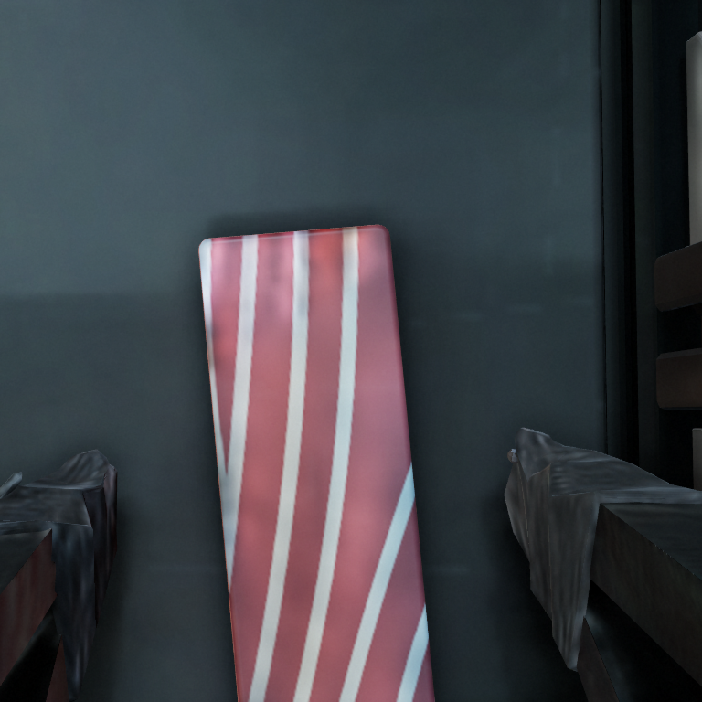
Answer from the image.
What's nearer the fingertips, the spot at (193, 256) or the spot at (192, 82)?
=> spot at (193, 256)
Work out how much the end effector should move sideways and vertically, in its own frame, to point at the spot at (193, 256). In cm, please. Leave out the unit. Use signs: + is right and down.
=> [-1.5, -1.9]
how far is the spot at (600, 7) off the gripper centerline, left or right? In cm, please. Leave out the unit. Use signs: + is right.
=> +4.6
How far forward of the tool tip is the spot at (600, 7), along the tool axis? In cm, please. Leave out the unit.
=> 4.8
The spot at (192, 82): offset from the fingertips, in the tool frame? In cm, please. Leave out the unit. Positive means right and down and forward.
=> [-1.5, -4.0, +4.0]
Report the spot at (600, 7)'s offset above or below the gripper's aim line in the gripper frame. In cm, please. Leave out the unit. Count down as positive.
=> -4.8
